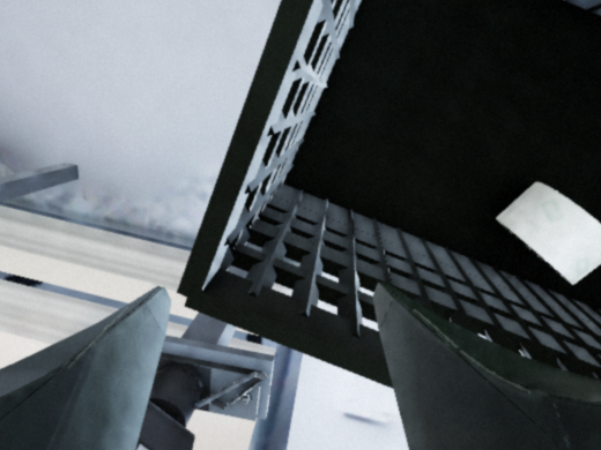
So how far away from us is pixel column 391, row 324 in this picture?
Approximately 126 millimetres.
What's the camera depth reading for pixel column 162, row 414?
About 388 millimetres from the camera.
For this image, determine the depth of pixel column 429, row 426.
Close to 99 millimetres.
How far apart are the tape roll at column 541, row 222 and pixel column 162, row 414 in real space, point to point?
The distance is about 423 millimetres.
Which is farther out, pixel column 10, row 314 or the tape roll at column 541, row 222?
Pixel column 10, row 314.
Given pixel column 45, row 219 and pixel column 492, row 252, return the one farther from the camera.
Pixel column 45, row 219.
If I'm looking through this camera, how far away is pixel column 549, row 211?
Maybe 347 millimetres.
If I drew a straight line from pixel column 10, row 314 to pixel column 45, row 219, how long would it be?
It comes to 468 millimetres.
